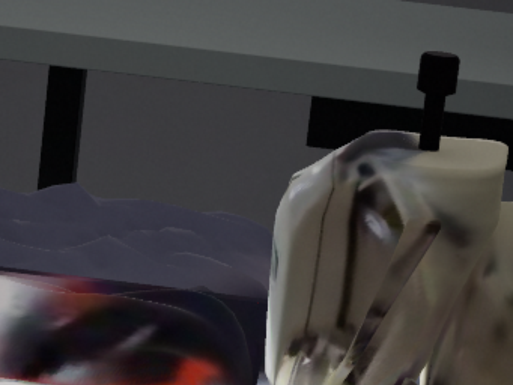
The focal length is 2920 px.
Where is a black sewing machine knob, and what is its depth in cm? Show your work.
Position in the image: (435, 69)
Edges: (428, 150), (441, 51)
Span in pixels = √((441 - 428)² + (150 - 51)²) = 100 px
Physical span ≈ 4.8 cm
Depth = focal length · physical span / span in pixels = 2920 · 4.8 / 100 = 140.2 cm
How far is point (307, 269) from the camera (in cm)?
137.7
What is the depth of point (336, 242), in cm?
136.9
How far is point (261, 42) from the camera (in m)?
3.19
